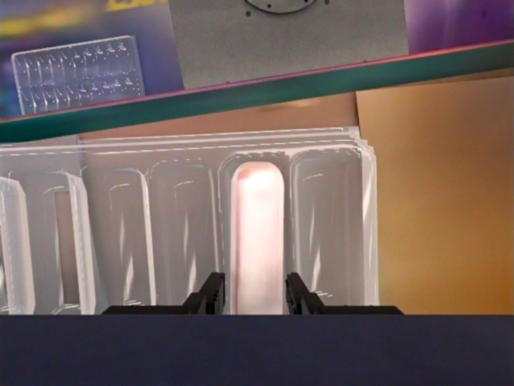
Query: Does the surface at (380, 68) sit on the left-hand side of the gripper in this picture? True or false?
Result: False
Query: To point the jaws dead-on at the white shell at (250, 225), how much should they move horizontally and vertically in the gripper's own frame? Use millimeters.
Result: 2 left, then 32 up
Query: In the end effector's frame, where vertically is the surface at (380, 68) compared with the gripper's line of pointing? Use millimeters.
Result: 133 up
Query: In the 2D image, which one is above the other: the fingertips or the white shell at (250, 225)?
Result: The white shell at (250, 225)
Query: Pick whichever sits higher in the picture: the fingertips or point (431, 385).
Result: The fingertips
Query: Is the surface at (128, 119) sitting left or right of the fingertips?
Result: left
